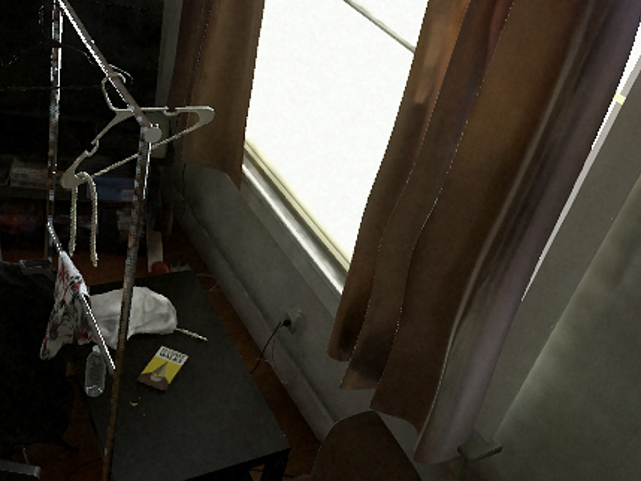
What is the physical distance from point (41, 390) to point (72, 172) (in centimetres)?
122.0

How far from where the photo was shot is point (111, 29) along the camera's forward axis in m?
3.182

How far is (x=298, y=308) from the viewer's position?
310.4 cm

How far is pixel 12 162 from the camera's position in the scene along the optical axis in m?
3.460

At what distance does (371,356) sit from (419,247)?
1.441ft

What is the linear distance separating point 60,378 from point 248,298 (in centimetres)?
105.9

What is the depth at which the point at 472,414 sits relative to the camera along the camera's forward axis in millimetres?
2135

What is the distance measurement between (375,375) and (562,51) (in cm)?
113.5

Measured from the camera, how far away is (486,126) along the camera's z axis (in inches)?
69.62

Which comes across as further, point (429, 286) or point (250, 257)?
point (250, 257)

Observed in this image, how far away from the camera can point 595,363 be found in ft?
6.297

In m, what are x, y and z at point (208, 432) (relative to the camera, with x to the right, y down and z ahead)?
(-0.360, 0.616, 2.454)

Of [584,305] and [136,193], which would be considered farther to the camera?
[584,305]

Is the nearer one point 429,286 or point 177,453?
point 429,286

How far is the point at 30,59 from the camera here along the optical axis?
10.531 feet

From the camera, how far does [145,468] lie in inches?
90.35

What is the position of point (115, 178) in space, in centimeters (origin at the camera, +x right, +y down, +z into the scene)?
(-94.3, -28.5, 349.3)
